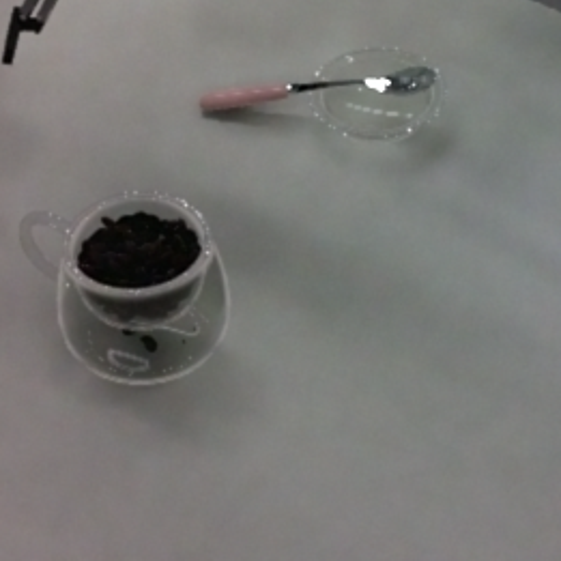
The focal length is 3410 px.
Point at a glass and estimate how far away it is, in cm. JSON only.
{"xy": [190, 336], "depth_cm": 205.8}
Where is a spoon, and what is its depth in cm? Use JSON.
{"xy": [400, 87], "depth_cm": 224.3}
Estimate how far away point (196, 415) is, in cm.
206.4
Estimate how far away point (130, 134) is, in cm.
225.9
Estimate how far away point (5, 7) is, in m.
2.363
